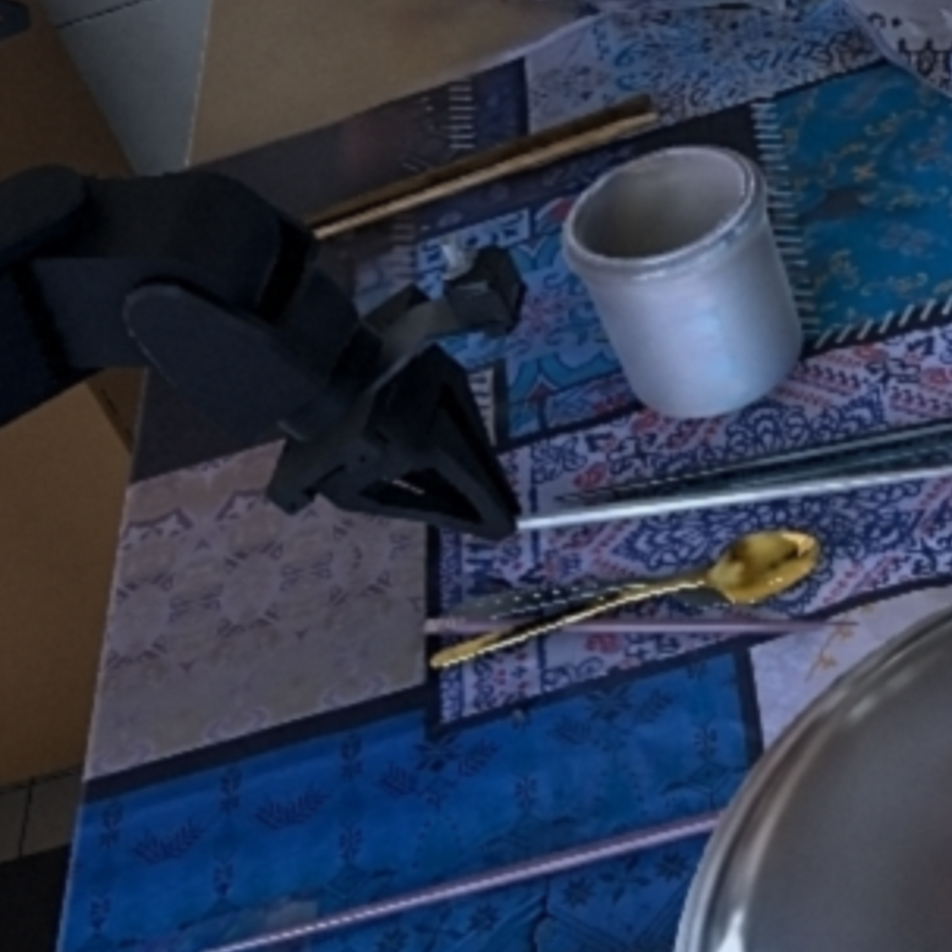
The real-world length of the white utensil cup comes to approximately 127 mm.
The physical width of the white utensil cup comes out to 88 mm.
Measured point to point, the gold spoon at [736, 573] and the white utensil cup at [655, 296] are 135 mm apart.
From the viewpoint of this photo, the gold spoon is 1025 mm away.
